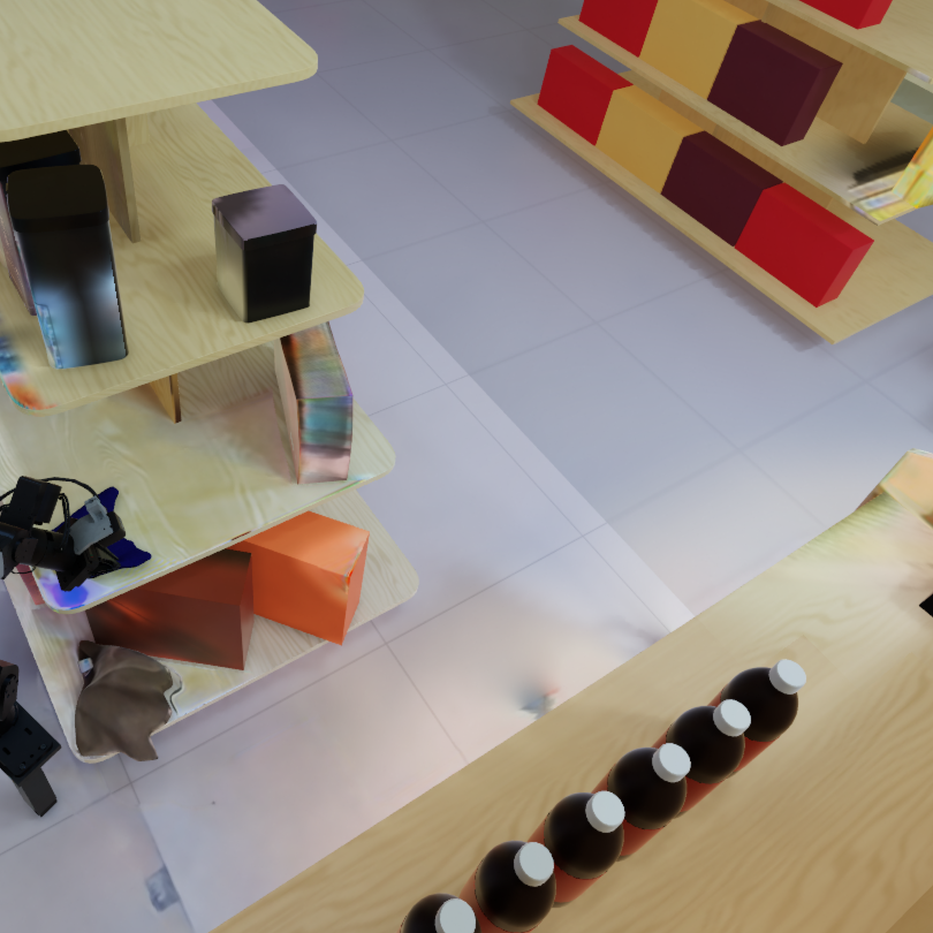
(1) Need the farther of the brown cloth at (116,685) and the dark tea tin at (86,326) from the camera.
Solution: Looks like the brown cloth.
(2) distance from camera to the thin box at (302,365)?
Solution: 1.48 m.
(3) dist the dark tea tin at (86,326) to the thin box at (302,365)?
Solution: They're about 0.40 m apart.
(4) is the brown cloth at (116,685) over 0.3 m wide
Solution: no
(5) Could a parallel gripper set to 0.3 m close around the dark tea tin at (86,326)?
Solution: yes
